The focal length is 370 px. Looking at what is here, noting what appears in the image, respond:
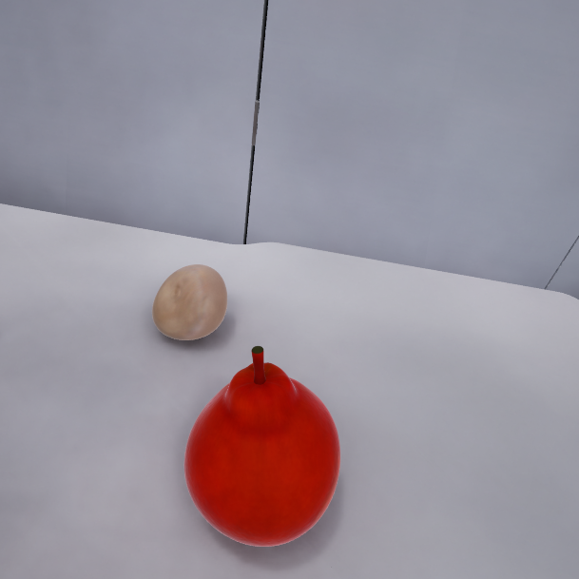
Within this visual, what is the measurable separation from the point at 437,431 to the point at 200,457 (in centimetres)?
18.2

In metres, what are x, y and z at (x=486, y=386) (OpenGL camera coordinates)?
(0.170, -0.084, -0.321)

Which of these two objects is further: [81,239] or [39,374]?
[81,239]

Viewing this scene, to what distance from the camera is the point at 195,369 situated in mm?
290

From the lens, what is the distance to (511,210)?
426mm

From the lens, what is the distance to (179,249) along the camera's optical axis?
0.43m

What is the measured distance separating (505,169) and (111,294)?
16.76 inches

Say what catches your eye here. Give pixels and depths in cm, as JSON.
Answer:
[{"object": "red round fruit", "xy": [240, 487], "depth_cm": 16.8}]

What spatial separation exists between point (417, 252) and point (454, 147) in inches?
5.02

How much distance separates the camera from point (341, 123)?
390 mm

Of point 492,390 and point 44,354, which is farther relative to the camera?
point 492,390

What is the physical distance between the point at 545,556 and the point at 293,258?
1.102ft

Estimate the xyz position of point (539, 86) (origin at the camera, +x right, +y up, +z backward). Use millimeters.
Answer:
(241, 195, -356)

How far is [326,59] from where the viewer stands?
1.178 ft

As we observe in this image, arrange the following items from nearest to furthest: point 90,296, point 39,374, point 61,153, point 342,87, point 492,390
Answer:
point 39,374
point 492,390
point 90,296
point 342,87
point 61,153

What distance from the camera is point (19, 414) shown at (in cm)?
24.0

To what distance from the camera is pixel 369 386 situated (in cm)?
30.2

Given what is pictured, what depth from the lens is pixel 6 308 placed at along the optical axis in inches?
12.36
